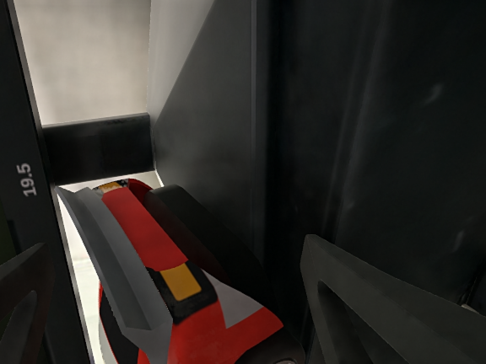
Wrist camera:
Laterally, pixel [74, 338] lies away from the gripper tips by 6 cm to the left.
In this camera frame, the fingers aim at pixel [74, 338] once they move down.
Pointing the TCP at pixel [19, 145] means moving it in the image up.
The fingertips would draw even with pixel [65, 151] after a forward move of 11 cm.
Centering the tool tip on pixel [19, 145] calls for a sideways translation of 7 cm to the left.
Pixel [74, 338] lies ahead of the gripper tips, along the gripper axis, by 5 cm.
To bring the tool in line with pixel [65, 151], nudge it left.
